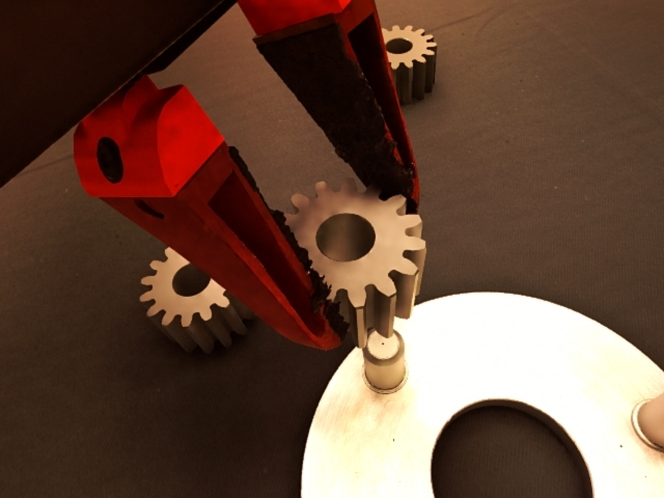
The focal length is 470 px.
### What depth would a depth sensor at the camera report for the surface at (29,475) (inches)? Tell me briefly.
7.0 inches from the camera.

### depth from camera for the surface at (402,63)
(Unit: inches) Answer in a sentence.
That's 10.0 inches.

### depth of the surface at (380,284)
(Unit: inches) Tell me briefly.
Maybe 4.5 inches.

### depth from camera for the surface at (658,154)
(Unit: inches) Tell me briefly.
Roughly 9.0 inches.

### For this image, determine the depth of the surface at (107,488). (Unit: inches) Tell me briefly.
About 6.8 inches.

